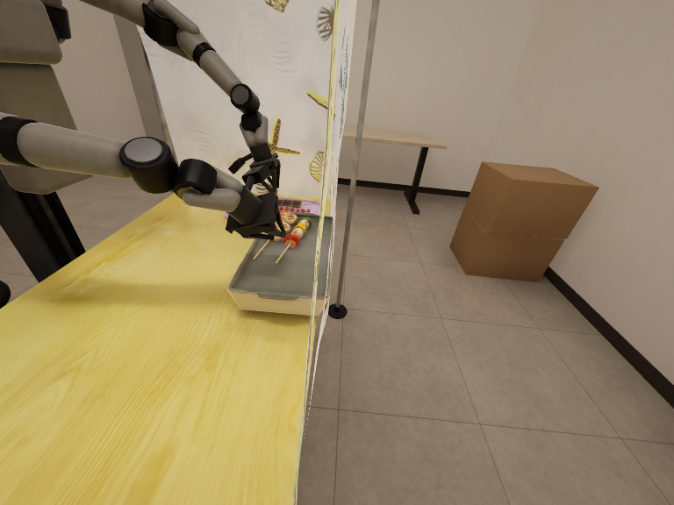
what is distance of the mixed vegetable skewer @ 297,229 to the camera
A) 698 mm B) 1433 mm

A

Work out how far the point at 373,409 is from the point at 256,387.
A) 1676 mm B) 476 mm C) 893 mm

C

Give an estimate of the distance between the point at 230,252 and the mixed vegetable skewer @ 297,229.
A) 98 mm B) 432 mm C) 206 mm D) 904 mm

C

Depth to the point at 426,269, please.
A) 11797 mm B) 3697 mm C) 6604 mm D) 2070 mm

D

depth of the point at 256,387
A) 208 mm B) 897 mm C) 1862 mm D) 432 mm

D

Find out if the point at 373,409 is farther than 1900 mm from the camera
A) No B) Yes

A

Work out which of the point at 230,252 and the point at 562,454 is closer to the camera.
A) the point at 230,252 B) the point at 562,454

A

